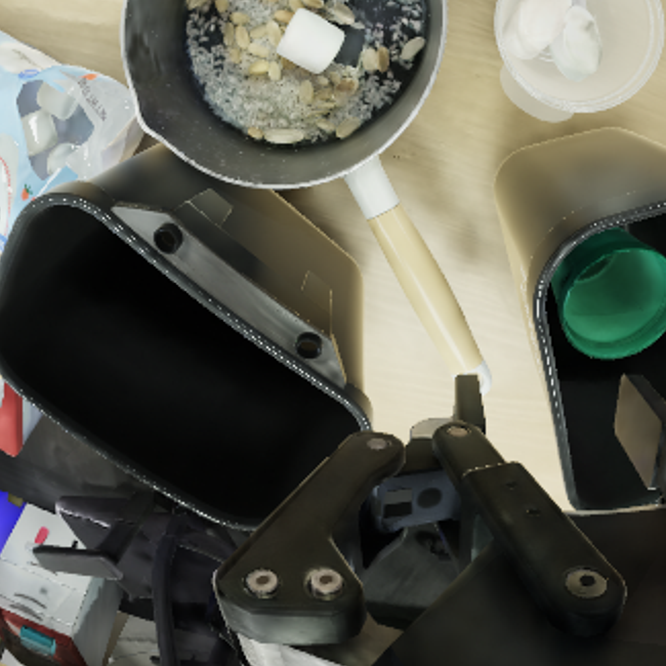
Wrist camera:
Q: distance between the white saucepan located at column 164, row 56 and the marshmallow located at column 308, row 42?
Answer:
Looks like 87 millimeters.
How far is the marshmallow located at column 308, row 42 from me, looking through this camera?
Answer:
It's about 257 millimeters away.
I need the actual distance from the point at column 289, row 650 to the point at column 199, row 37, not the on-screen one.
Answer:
About 321 millimeters apart.
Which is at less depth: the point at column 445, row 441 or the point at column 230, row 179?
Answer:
Pretty sure it's the point at column 445, row 441.
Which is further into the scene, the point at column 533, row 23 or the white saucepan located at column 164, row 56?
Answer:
The white saucepan located at column 164, row 56 is the more distant one.
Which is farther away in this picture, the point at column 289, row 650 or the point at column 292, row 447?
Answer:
The point at column 292, row 447 is deeper.
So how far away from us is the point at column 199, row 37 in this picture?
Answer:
284 millimeters, roughly.
